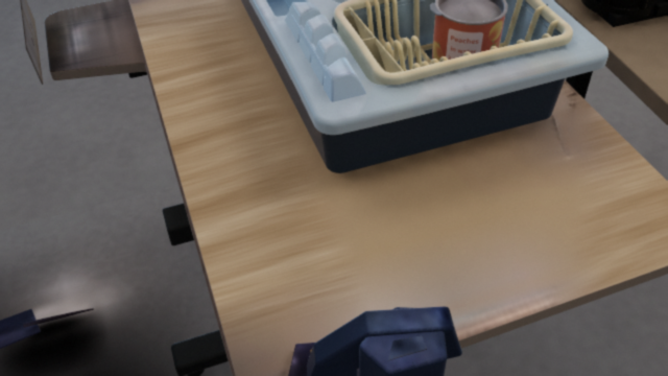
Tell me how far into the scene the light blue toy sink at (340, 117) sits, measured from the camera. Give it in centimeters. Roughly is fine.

About 54 cm

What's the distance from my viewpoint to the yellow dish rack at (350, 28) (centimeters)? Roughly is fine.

About 61 cm

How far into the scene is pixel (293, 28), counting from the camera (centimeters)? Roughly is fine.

About 62 cm

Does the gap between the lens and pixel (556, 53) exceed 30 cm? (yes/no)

Yes

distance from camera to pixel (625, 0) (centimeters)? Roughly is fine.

About 81 cm

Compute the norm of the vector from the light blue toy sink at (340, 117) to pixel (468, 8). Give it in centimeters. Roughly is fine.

About 19 cm

